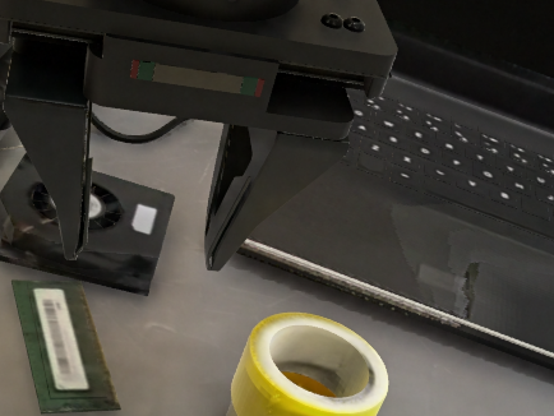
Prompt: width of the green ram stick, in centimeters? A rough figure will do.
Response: Roughly 3 centimeters.

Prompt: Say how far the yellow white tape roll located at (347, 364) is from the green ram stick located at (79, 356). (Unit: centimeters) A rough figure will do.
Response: Roughly 9 centimeters.

